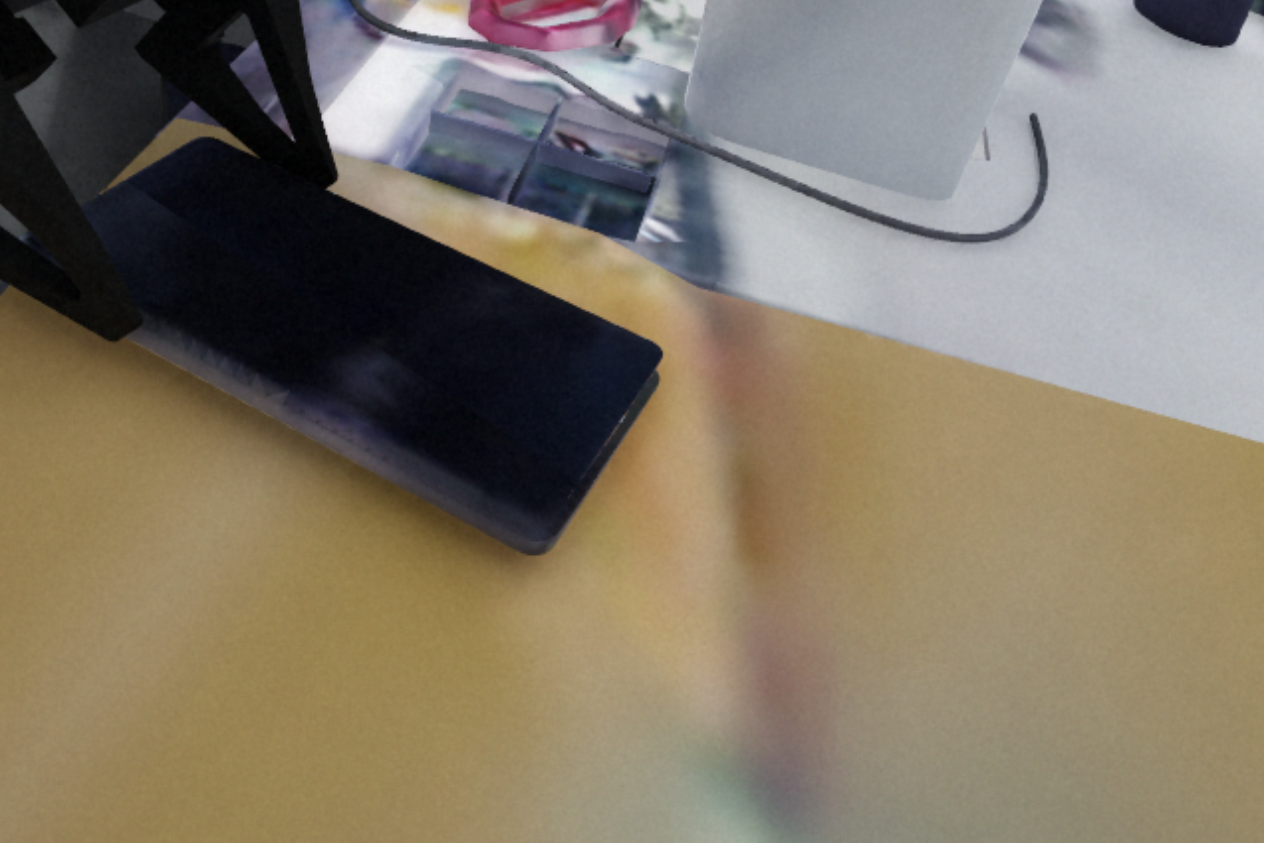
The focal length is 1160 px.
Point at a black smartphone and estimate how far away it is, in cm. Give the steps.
Location: (483, 346)
Edges: (111, 188), (610, 460)
Size in the image = √((610 − 111)² + (460 − 188)²) = 568 px
Actual size ≈ 17.1 cm
Depth = focal length × actual size / size in the image = 1160 × 17.1 / 568 = 34.9 cm
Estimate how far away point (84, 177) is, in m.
0.937
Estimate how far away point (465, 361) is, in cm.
32.8
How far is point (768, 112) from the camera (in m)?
0.479
